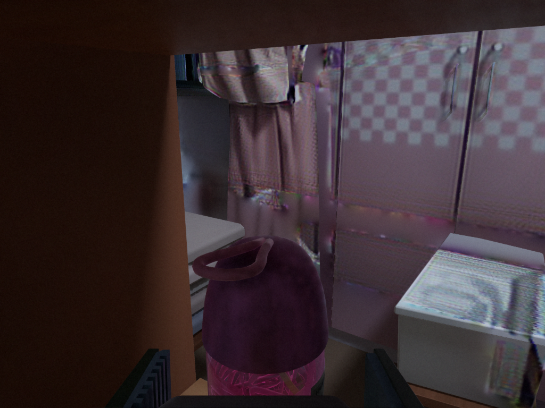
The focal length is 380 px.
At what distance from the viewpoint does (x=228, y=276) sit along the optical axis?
77 mm

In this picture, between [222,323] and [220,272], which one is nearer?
[220,272]

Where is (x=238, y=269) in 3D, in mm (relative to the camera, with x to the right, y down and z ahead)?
(-7, 13, 78)

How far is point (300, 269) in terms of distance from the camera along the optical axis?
0.329ft

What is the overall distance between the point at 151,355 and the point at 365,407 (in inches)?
2.85

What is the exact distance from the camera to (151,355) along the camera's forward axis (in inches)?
4.88

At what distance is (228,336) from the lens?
9.8cm

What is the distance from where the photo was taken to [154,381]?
112 mm

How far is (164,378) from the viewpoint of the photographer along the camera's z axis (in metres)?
0.122

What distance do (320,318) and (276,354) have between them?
0.015 meters

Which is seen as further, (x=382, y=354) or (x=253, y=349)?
(x=382, y=354)

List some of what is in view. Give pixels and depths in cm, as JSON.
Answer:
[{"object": "purple bottle cap", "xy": [265, 310], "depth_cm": 9.5}]

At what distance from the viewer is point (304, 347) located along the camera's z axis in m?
0.099

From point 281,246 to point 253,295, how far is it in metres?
0.016

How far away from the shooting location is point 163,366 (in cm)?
12.1

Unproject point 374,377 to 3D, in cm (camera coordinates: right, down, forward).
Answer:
(3.1, 5.3, 11.6)

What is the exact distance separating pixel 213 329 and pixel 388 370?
55mm
